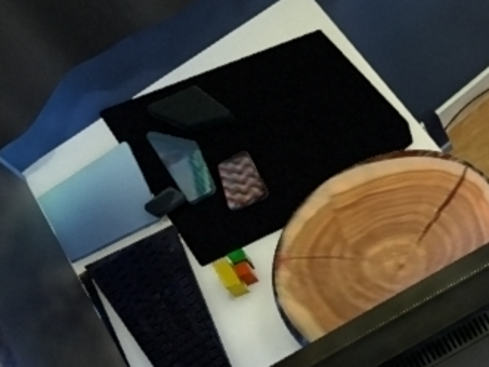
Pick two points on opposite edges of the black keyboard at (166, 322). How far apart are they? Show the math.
Real size ≈ 12.7 cm
Edge pixels: (134, 339), (206, 303)
Apparent size = √((206 − 134)² + (339 − 303)²) = 80 px
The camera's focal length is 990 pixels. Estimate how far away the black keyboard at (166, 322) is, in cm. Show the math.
Distance = focal length × real size ÷ apparent size = 990 × 12.7 ÷ 80 = 157.2 cm
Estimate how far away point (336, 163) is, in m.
1.619
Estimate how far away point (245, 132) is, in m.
1.717
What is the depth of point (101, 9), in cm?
166.7
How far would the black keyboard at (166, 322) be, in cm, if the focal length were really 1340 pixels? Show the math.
Distance = focal length × real size ÷ apparent size = 1340 × 12.7 ÷ 80 = 212.7 cm
